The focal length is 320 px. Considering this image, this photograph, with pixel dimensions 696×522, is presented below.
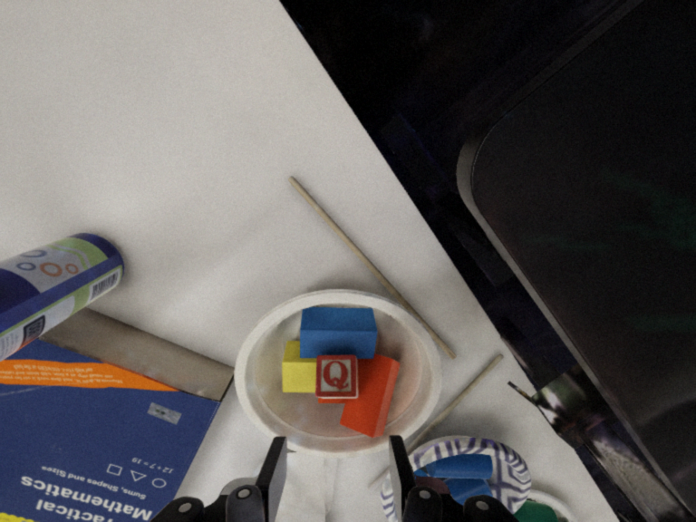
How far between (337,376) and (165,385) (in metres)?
0.142

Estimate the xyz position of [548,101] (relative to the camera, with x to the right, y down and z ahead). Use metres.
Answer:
(0.062, -0.049, 0.099)

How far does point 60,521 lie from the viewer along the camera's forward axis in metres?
0.308

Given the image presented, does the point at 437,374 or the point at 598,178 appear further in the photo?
the point at 437,374

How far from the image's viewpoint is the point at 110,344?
0.260 meters

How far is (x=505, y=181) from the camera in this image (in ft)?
0.352

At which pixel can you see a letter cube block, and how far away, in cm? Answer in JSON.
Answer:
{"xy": [330, 367], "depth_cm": 23.9}

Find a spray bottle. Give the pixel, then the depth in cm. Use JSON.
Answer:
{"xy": [43, 285], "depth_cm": 19.2}

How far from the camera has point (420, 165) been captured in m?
0.887

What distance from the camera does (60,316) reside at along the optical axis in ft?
0.672

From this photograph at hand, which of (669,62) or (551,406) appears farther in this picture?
(551,406)

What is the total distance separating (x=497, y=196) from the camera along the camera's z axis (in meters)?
0.109

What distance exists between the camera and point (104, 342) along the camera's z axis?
10.20 inches

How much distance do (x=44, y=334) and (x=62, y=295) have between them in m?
0.067

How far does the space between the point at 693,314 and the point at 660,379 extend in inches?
1.24

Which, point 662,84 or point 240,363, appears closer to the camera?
point 662,84

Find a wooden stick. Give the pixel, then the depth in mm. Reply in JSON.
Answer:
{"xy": [435, 336], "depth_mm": 290}

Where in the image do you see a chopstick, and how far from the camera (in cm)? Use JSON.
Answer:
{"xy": [464, 393], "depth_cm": 31.5}

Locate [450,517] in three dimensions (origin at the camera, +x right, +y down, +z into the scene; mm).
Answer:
(35, 89, 110)

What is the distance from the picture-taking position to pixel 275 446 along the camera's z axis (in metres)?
0.148

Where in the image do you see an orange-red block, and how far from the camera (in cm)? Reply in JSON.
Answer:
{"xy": [373, 401], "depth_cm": 25.2}
